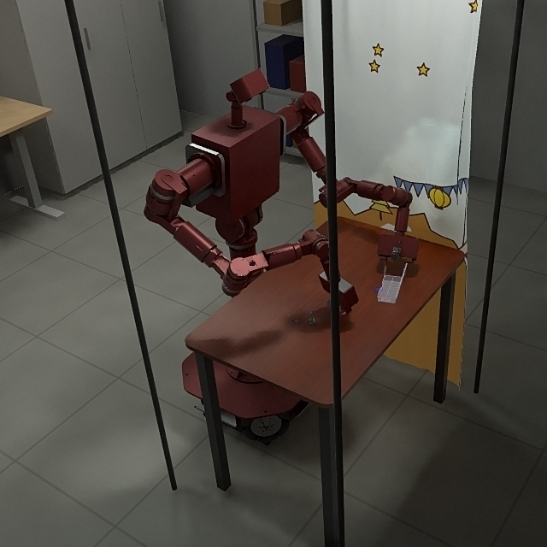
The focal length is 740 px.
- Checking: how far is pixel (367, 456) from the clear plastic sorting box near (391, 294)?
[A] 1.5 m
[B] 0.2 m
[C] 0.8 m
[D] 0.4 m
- C
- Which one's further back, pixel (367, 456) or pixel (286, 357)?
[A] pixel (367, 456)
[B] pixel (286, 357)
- A
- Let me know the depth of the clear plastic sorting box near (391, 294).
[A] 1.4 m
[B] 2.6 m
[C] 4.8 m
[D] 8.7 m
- B
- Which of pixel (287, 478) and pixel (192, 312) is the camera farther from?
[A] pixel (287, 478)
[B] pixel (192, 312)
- B
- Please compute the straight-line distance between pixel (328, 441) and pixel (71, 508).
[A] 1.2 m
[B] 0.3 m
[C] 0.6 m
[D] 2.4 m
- A
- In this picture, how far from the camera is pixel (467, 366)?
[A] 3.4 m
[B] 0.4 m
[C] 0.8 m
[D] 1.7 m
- A
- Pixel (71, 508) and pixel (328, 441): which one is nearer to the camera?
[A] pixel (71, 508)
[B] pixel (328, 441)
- B
